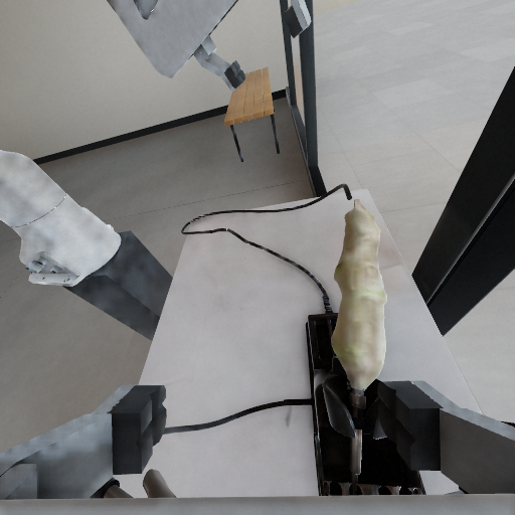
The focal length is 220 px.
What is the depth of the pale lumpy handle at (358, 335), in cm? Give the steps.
Physical size: about 18.8 cm
Opposite edges: (357, 417), (361, 204)
Size in the image = sqrt((361 - 357)^2 + (417 - 204)^2) = 213 px
Depth = focal length * physical size / size in the image = 220 * 18.8 / 213 = 19.4 cm
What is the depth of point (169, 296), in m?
0.407
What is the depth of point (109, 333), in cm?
132.6
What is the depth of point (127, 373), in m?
1.139
